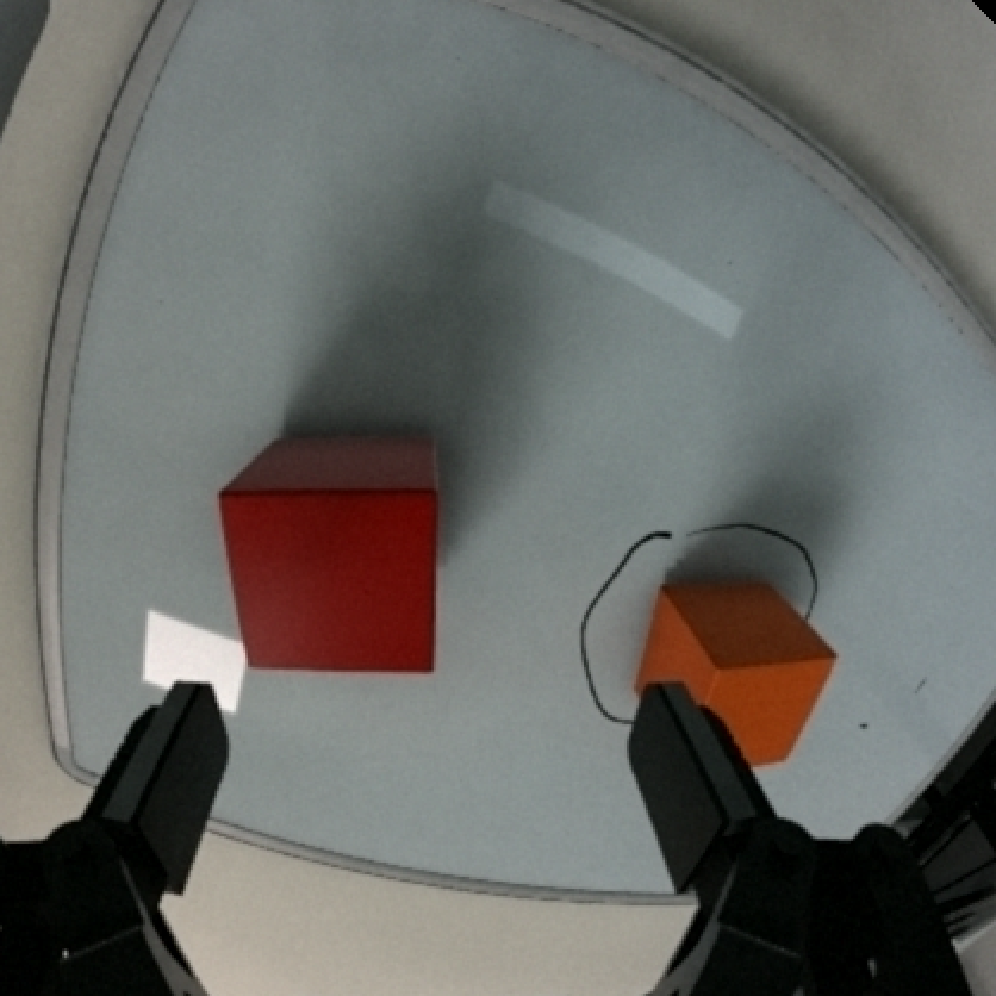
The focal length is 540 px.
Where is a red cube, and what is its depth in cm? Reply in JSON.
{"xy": [339, 584], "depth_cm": 12.5}
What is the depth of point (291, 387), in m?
0.154
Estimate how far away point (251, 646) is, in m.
0.133
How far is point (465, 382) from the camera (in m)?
0.153
